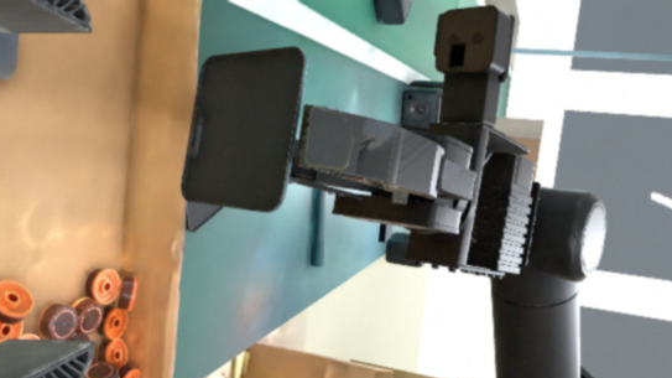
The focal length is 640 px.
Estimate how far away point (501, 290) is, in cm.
54.8
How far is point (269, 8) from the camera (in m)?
0.716
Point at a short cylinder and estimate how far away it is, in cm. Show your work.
Position in the image: (99, 281)
Edge pixels: (38, 333), (134, 277)
Span in pixels = √((134 − 38)² + (333 − 277)²) = 111 px
Real span ≈ 8.5 cm
Depth = focal length × real span ÷ span in pixels = 640 × 8.5 ÷ 111 = 49.0 cm
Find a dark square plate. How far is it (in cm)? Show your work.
Position in the image: (254, 120)
Edge pixels: (230, 208), (256, 51)
Span in pixels = √((256 − 230)² + (208 − 51)²) = 159 px
Real span ≈ 7.5 cm
Depth = focal length × real span ÷ span in pixels = 640 × 7.5 ÷ 159 = 30.2 cm
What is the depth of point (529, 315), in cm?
53.9
